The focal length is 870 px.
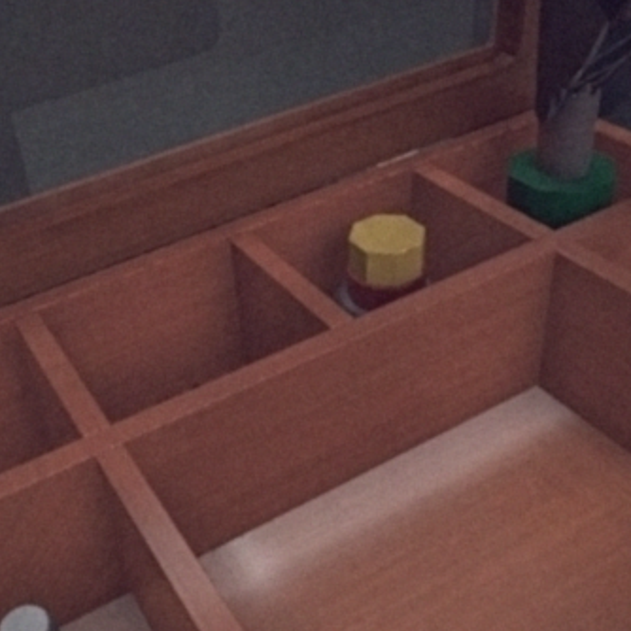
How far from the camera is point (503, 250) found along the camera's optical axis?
25.7cm

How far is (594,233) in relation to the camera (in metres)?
0.25

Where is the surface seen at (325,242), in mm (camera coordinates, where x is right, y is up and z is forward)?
(3, 23, 274)

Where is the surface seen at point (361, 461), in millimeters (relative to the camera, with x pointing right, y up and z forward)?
(12, -39, 239)

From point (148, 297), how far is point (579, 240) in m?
0.12

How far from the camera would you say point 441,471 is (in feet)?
0.80

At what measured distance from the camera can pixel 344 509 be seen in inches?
9.16

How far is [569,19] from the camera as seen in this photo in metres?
0.22

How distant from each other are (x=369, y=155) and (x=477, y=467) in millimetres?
100

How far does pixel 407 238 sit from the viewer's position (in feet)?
0.81

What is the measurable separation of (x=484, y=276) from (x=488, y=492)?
56mm

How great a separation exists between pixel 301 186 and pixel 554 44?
81 millimetres

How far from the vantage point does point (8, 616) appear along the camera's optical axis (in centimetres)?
15.6

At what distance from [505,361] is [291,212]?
0.07 meters

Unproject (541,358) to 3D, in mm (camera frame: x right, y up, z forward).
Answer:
(64, -12, 262)

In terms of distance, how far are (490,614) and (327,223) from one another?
12.1cm

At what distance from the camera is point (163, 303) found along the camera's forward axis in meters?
0.25

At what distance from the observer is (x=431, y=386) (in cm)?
24.0
